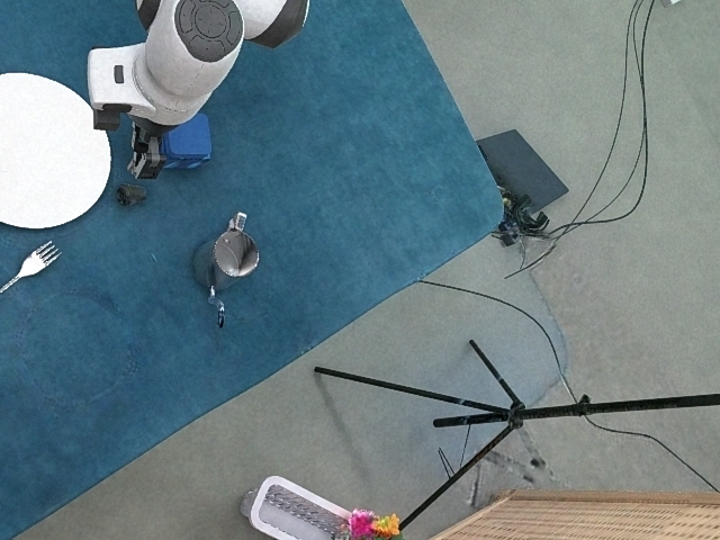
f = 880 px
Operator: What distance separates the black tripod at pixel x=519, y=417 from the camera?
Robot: 6.2 feet
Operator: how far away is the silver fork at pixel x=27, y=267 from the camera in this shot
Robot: 3.6 feet
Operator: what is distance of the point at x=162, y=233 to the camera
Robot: 4.0 feet
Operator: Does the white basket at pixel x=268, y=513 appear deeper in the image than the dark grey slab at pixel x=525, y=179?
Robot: No
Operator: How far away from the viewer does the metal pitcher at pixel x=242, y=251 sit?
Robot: 4.1 feet
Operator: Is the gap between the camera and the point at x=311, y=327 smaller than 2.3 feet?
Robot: No
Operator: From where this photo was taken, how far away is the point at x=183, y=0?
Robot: 2.8 feet
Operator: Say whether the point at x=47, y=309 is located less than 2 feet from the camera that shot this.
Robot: No
